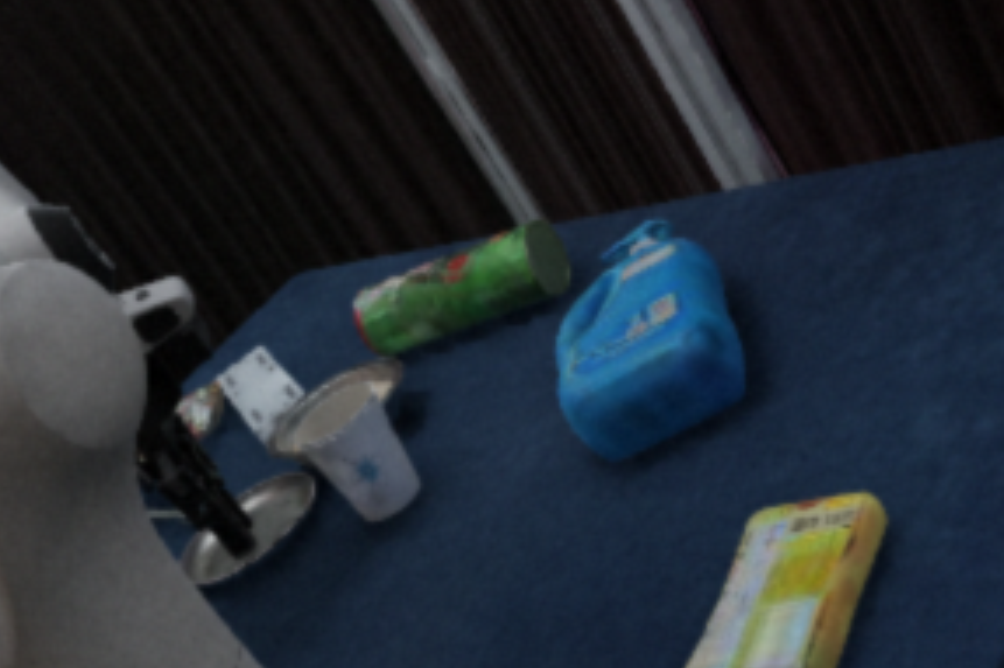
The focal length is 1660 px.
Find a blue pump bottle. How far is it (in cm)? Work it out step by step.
Location: (652, 368)
Edge pixels: (559, 390), (727, 307)
Span in pixels = √((727 - 559)² + (390 - 307)²) = 187 px
True span ≈ 12.8 cm
Depth = focal length × true span / span in pixels = 1660 × 12.8 / 187 = 113.6 cm
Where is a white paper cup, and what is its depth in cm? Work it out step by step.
Location: (358, 428)
Edge pixels: (323, 402), (411, 499)
Span in pixels = √((411 - 323)² + (499 - 402)²) = 131 px
True span ≈ 10.5 cm
Depth = focal length × true span / span in pixels = 1660 × 10.5 / 131 = 133.1 cm
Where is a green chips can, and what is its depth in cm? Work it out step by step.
Location: (418, 295)
Edge pixels: (362, 331), (565, 249)
Span in pixels = √((565 - 362)² + (331 - 249)²) = 219 px
True span ≈ 20.0 cm
Depth = focal length × true span / span in pixels = 1660 × 20.0 / 219 = 151.6 cm
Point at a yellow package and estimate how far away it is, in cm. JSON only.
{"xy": [753, 641], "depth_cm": 85.9}
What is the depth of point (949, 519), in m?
0.886
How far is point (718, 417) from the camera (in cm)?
111.2
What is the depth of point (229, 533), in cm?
126.3
